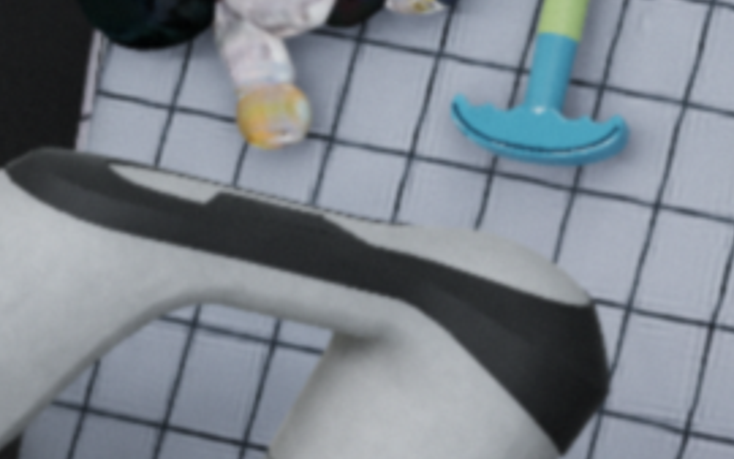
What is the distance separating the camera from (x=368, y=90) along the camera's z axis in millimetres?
2590

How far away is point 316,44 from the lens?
8.542ft

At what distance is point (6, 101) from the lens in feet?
10.69

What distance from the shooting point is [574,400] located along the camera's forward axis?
2121mm

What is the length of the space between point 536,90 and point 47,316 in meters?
0.58

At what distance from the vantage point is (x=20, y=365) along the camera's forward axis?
2003 millimetres

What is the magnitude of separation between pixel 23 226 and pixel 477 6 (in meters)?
0.61

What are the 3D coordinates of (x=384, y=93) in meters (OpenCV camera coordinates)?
(0.008, -0.061, 2.588)

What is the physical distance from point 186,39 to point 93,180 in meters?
0.56

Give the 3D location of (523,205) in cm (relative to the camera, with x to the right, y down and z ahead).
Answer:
(6.9, -1.1, 255.5)

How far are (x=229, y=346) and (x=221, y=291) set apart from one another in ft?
1.71

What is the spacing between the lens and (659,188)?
2.54 m

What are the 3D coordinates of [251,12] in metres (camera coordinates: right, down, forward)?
(-0.052, -0.097, 2.572)

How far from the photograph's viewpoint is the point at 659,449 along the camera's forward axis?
250.5 cm

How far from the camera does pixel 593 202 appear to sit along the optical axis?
8.354ft

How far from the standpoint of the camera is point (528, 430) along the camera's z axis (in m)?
2.12
